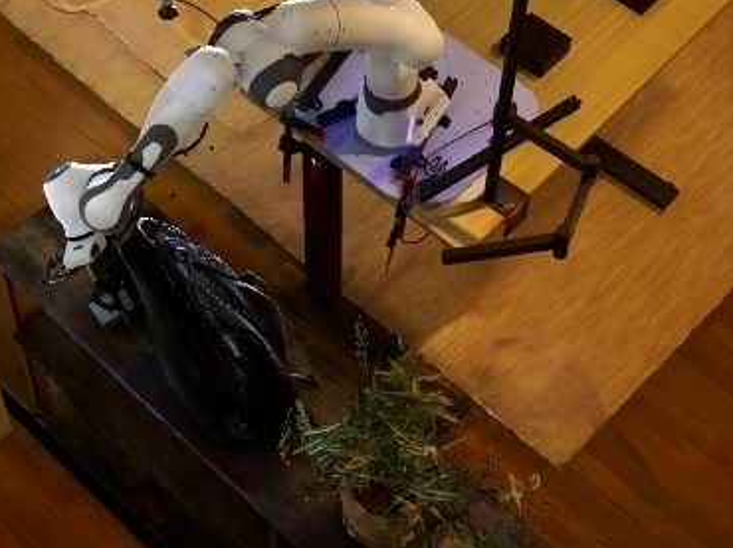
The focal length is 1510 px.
Using depth, how far is the green potted palm plant seen at (x=381, y=493) from the black backpack seen at (x=195, y=299)?
A: 0.51 meters B: 0.32 meters C: 0.20 meters
Answer: A
Give me the depth of the black backpack seen at (x=195, y=299).
A: 6.03 meters B: 13.12 meters C: 2.78 meters
Answer: C
What is the Euclidean distance between pixel (x=698, y=404) and pixel (x=72, y=125)?
A: 3.54 meters B: 1.99 meters C: 1.11 meters
Answer: B
Estimate how far from the lens the green potted palm plant seen at (x=381, y=493) is.
A: 4.12 meters B: 2.84 meters
Answer: B
Pixel (x=34, y=56): less than 9 meters from camera?
A: No B: Yes
Answer: B
